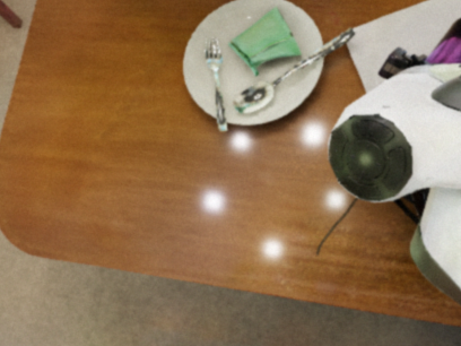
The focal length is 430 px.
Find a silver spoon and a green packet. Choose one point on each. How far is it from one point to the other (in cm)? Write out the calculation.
Silver spoon: pixel (245, 104), depth: about 66.6 cm
Green packet: pixel (260, 39), depth: about 66.2 cm
Gap in the image plane: about 10.3 cm
Depth gap = 66.6 - 66.2 = 0.4 cm
Distance = sqrt(gap in the image plane^2 + depth gap^2) = sqrt(10.3^2 + 0.4^2) = 10.3 cm
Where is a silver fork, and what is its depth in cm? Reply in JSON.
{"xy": [219, 100], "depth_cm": 65.4}
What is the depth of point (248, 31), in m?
0.680
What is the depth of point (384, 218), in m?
0.599
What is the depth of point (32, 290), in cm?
157.7
